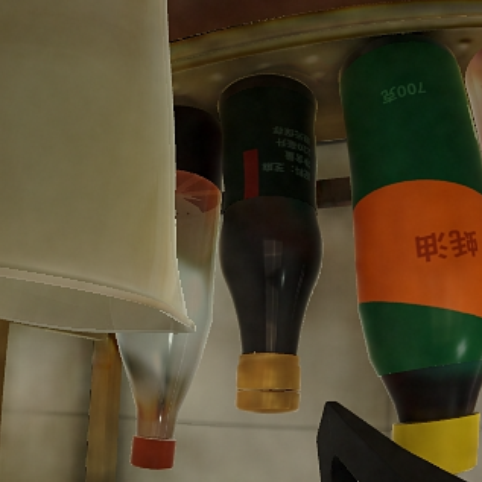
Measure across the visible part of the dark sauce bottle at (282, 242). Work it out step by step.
True size ≈ 5.8 cm
Edges: (219, 243), (322, 242)
Size in the image = sqrt((322 - 219)^2 + (243 - 242)^2) = 103 px
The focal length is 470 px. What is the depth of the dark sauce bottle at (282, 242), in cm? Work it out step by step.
Depth = focal length * true size / size in the image = 470 * 5.8 / 103 = 26.5 cm
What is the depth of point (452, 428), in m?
0.186
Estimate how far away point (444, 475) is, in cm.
7.0
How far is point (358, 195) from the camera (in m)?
0.232
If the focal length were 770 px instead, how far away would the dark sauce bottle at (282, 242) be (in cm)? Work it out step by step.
Depth = focal length * true size / size in the image = 770 * 5.8 / 103 = 43.4 cm
